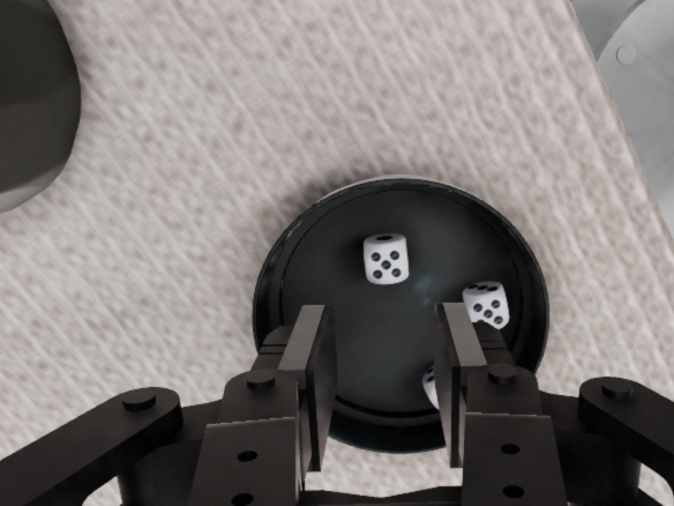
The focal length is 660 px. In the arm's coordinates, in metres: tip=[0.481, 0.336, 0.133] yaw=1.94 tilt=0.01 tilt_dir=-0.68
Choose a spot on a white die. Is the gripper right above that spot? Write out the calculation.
White die: at (377, 251)
Spot straight below the gripper: (386, 290)
Error right in the picture ~ -0.002 m
Error up in the picture ~ 0.015 m
Picture right, in the arm's axes = (cos(yaw), sin(yaw)) = (cos(1.94), sin(1.94)) = (-0.361, 0.933)
Picture up, in the arm's axes = (-sin(yaw), cos(yaw)) = (-0.933, -0.361)
Move = error right * picture right + error up * picture up = -0.002 * (-0.361, 0.933) + 0.015 * (-0.933, -0.361) = (-0.013, -0.007) m
Goal = tip + move = (0.481, 0.336) + (-0.013, -0.007) = (0.468, 0.329) m
Distance to move = sqrt((-0.013)**2 + (-0.007)**2) = 0.015 m
Lined up (within 0.02 m)? 0.015 < 0.02, so yes
